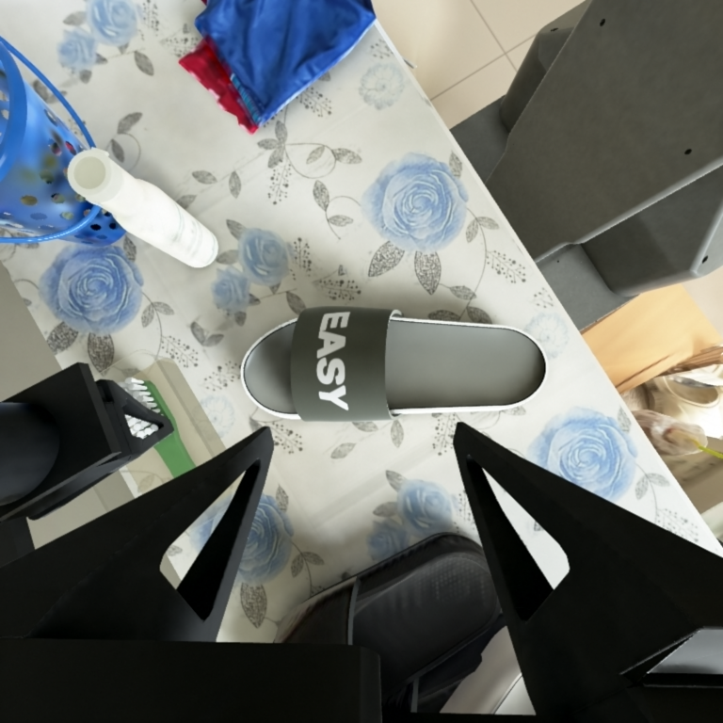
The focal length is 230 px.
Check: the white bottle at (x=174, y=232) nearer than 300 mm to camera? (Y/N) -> Y
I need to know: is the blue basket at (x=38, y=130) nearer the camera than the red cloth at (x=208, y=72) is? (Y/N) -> Y
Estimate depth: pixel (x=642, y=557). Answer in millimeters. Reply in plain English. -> Depth: 41 mm.
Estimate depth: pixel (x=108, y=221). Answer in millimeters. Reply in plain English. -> Around 233 mm.
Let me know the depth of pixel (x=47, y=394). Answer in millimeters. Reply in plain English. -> About 144 mm.
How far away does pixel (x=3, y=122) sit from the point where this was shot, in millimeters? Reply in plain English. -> 205 mm from the camera.
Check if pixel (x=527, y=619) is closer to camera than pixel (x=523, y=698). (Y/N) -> Y
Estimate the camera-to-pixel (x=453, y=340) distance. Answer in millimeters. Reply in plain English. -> 224 mm or so.
